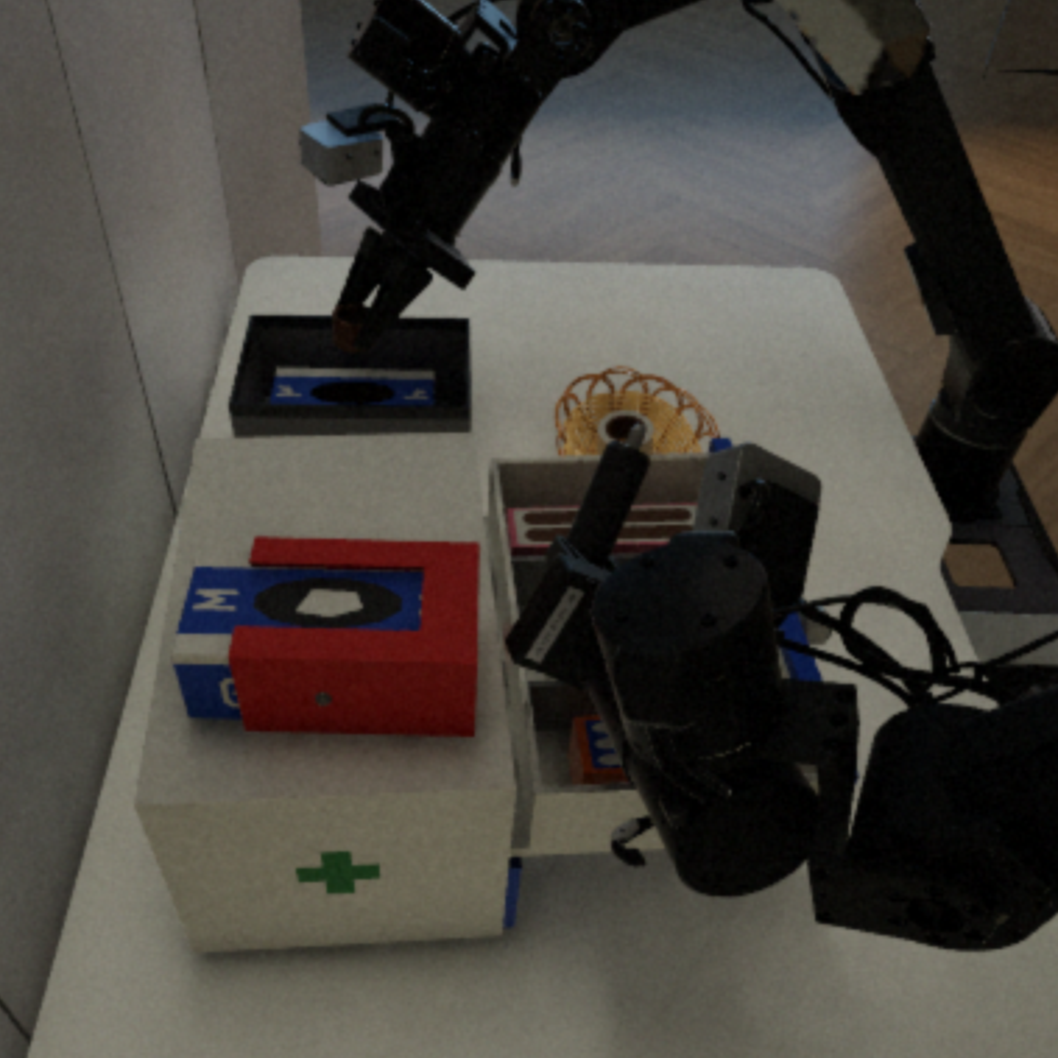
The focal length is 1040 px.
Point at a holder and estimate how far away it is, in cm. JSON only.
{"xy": [439, 702], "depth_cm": 45.6}
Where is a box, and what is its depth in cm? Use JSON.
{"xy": [386, 593], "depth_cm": 46.8}
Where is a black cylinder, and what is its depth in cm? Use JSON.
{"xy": [593, 515], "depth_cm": 51.1}
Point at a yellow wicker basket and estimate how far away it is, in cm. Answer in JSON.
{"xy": [576, 417], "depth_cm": 82.7}
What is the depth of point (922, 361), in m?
2.330
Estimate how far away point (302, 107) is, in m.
1.273
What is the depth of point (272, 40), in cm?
112.2
